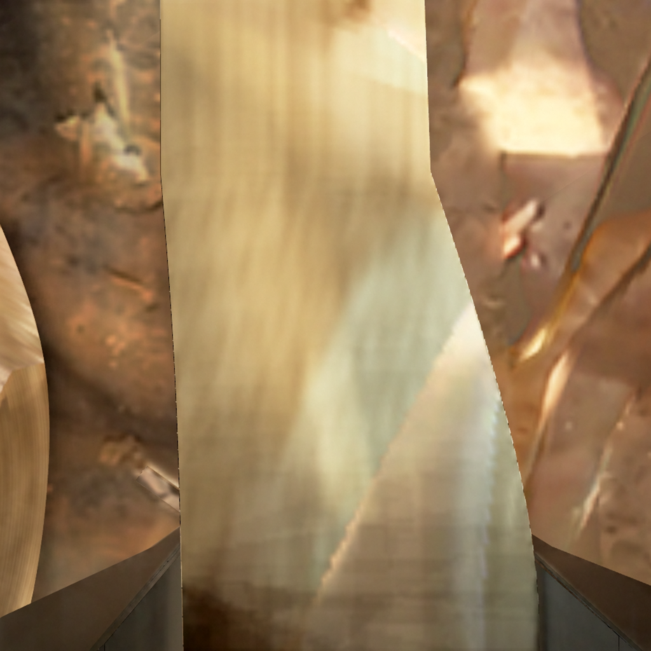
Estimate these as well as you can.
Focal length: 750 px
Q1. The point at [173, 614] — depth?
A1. about 13.5 centimetres

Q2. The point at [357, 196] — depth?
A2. about 13.9 centimetres

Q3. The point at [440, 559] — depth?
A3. about 12.8 centimetres

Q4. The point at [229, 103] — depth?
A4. about 14.0 centimetres

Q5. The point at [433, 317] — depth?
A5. about 13.5 centimetres

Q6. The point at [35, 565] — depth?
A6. about 18.9 centimetres

